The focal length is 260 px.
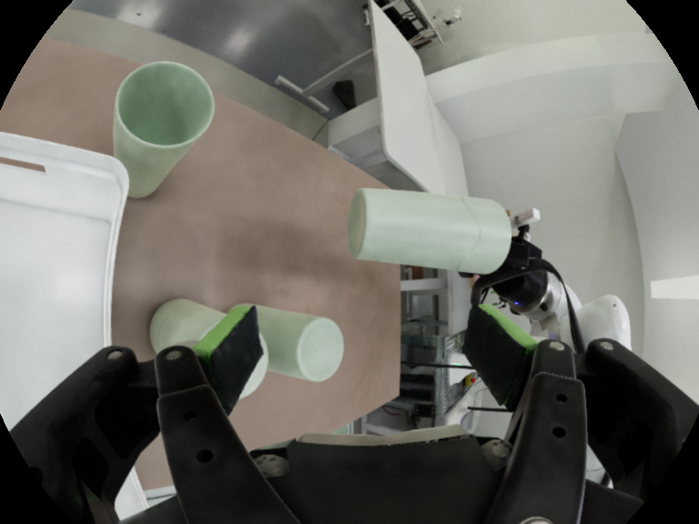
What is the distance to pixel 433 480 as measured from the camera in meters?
0.027

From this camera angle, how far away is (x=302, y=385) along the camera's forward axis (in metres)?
0.421

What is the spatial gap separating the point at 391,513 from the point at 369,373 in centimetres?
60.0

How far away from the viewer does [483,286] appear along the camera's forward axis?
0.345m

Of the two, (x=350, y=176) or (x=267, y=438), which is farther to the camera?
(x=350, y=176)

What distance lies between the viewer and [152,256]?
25.8 centimetres

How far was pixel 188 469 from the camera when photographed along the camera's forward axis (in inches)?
0.82

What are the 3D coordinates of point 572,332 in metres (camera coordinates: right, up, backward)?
(0.308, -0.097, -0.260)

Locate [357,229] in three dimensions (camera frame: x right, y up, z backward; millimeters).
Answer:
(7, 30, -240)

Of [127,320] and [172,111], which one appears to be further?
[127,320]

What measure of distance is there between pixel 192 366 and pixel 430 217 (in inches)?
8.35

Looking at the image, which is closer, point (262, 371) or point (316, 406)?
point (262, 371)

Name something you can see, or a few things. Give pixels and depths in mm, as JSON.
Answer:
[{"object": "green cup", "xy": [377, 221], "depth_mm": 213}]

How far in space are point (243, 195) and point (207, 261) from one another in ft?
0.387

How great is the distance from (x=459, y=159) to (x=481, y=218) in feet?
5.536

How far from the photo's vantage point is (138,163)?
0.157 metres

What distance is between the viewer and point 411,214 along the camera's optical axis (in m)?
0.219

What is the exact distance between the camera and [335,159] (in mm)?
551
